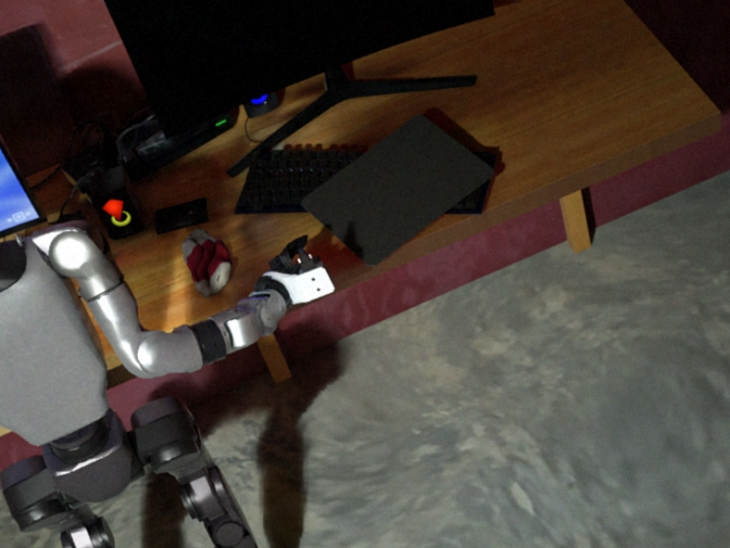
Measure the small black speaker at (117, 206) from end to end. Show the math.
Physical size ≈ 12.1 cm
Opposite edges: (101, 172), (132, 235)
Size in the image = √((132 − 101)² + (235 − 172)²) = 70 px
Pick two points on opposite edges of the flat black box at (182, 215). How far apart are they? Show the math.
Physical size ≈ 9.7 cm
Opposite edges: (154, 223), (208, 209)
Size in the image = √((208 − 154)² + (223 − 209)²) = 56 px
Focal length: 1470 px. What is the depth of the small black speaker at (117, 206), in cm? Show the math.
Distance = focal length × physical size / size in the image = 1470 × 12.1 / 70 = 254.1 cm
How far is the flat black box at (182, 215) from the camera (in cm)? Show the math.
Distance = focal length × physical size / size in the image = 1470 × 9.7 / 56 = 254.6 cm
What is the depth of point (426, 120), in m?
2.508
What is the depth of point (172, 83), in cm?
249.9
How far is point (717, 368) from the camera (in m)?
2.982
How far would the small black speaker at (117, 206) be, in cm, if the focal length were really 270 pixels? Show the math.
Distance = focal length × physical size / size in the image = 270 × 12.1 / 70 = 46.7 cm
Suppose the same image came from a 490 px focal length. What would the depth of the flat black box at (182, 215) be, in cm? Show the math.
Distance = focal length × physical size / size in the image = 490 × 9.7 / 56 = 84.9 cm
